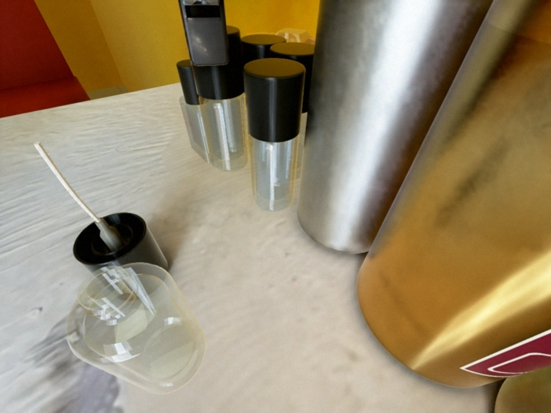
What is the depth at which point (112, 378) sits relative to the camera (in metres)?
0.11

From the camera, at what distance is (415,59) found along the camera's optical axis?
78mm

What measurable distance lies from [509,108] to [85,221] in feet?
0.73

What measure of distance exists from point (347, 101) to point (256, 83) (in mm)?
49

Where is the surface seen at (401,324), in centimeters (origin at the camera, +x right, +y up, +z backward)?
(5.1, -4.7, -9.9)

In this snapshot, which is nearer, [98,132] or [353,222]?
[353,222]

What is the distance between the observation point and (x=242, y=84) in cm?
16.3

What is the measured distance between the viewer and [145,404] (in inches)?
4.09

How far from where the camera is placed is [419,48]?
76 millimetres

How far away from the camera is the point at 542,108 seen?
0.04 metres

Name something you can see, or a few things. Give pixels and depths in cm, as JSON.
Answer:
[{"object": "round bottle", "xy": [222, 137], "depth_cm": 17.7}, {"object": "black dropper cap", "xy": [129, 235], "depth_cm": 13.2}]

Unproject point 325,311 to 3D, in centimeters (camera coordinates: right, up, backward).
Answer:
(2.7, -5.7, -13.2)

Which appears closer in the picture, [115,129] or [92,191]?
[92,191]

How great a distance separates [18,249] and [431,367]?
0.24 meters

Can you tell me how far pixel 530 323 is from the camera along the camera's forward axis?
0.206ft

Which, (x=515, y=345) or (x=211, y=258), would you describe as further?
(x=211, y=258)

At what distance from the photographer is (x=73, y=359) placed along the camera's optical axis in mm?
115
